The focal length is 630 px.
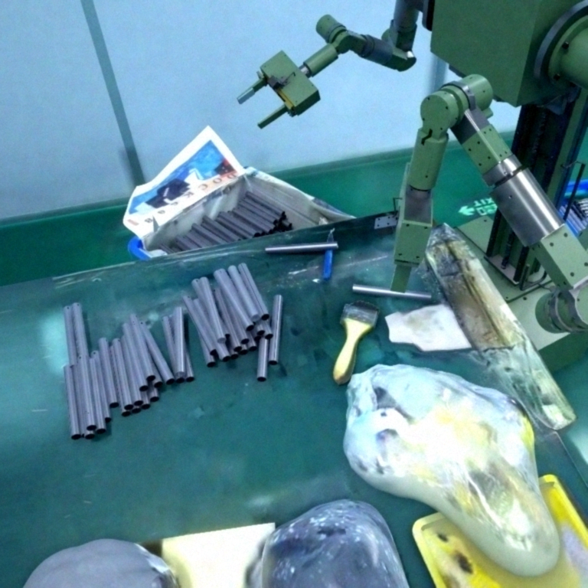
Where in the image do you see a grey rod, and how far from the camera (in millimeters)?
(249,302), 1055 millimeters

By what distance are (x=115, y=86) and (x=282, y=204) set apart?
38.03 inches

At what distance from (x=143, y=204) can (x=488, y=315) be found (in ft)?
3.261

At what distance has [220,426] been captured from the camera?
38.34 inches

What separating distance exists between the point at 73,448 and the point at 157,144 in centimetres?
171.5

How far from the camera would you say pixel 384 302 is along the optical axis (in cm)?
112.7

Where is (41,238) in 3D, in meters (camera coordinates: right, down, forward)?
(-1.010, -0.222, 2.505)

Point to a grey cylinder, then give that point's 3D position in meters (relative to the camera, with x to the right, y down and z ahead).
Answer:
[422,295], at (0.228, 0.002, 1.113)

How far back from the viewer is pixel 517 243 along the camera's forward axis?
1786mm

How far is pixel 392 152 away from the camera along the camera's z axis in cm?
270.7

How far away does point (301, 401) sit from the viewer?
3.269 ft

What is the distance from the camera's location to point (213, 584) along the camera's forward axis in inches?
32.07

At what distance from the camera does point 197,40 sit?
2.192 meters

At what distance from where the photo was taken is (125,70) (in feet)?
7.277

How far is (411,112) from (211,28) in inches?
35.06

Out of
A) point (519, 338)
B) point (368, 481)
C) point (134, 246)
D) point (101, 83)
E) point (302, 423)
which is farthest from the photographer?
point (101, 83)

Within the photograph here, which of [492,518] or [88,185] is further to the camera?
[88,185]

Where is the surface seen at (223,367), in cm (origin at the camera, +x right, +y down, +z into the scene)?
(-11.9, 12.4, 104.9)

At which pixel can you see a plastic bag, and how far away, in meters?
(488, 462), 0.823 meters
